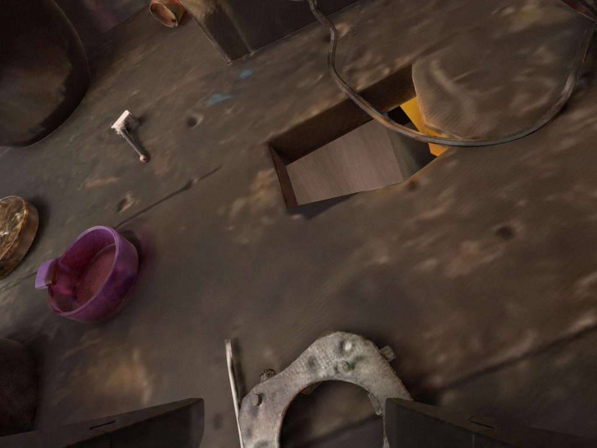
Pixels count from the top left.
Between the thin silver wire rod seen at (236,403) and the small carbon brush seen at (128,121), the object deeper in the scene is the small carbon brush.
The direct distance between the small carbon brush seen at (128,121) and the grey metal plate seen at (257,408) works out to 24.6 cm.
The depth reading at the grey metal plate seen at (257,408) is 15.5 cm.
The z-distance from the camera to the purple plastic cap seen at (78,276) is 25.2 cm.
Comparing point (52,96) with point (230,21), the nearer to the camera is point (230,21).
